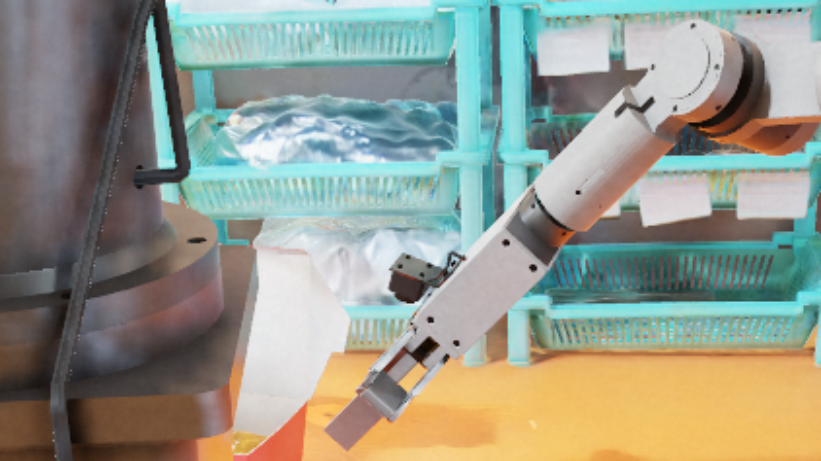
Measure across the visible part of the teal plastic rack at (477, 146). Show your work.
Physical size ≈ 30.3 cm
Edge pixels: (194, 103), (499, 110)
Apparent size = √((499 - 194)² + (110 - 103)²) = 305 px
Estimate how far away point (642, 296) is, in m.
1.535
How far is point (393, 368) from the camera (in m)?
1.155
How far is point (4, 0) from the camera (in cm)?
42.9
